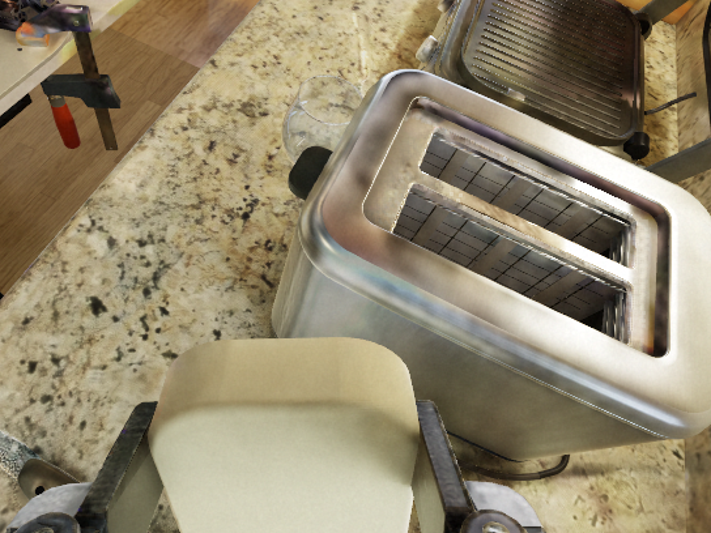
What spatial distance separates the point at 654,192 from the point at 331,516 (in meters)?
0.320

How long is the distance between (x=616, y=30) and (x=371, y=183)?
0.552 m

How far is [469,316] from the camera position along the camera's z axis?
0.856ft

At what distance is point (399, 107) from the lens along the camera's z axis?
318mm

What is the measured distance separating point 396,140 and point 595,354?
17.4 cm

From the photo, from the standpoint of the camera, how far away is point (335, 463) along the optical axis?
4.66 inches

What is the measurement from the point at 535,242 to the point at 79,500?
0.930 feet

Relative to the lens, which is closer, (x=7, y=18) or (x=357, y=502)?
(x=357, y=502)

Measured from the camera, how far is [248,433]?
0.357ft

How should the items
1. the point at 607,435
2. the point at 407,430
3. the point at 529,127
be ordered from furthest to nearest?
1. the point at 529,127
2. the point at 607,435
3. the point at 407,430

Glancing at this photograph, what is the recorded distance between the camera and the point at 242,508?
0.129m

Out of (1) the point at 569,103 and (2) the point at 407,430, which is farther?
(1) the point at 569,103

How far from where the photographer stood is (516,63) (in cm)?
55.3

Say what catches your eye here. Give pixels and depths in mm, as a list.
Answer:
- bread [263, 503]: 128 mm
- silver toaster [510, 243]: 327 mm
- utensil [5, 444]: 339 mm

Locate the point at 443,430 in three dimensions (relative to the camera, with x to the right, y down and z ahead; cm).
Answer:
(2.0, 3.8, 11.6)

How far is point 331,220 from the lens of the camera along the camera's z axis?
26.5cm

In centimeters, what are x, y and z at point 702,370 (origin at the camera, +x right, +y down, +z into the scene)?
(19.2, 5.7, 28.4)

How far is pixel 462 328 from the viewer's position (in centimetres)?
26.2
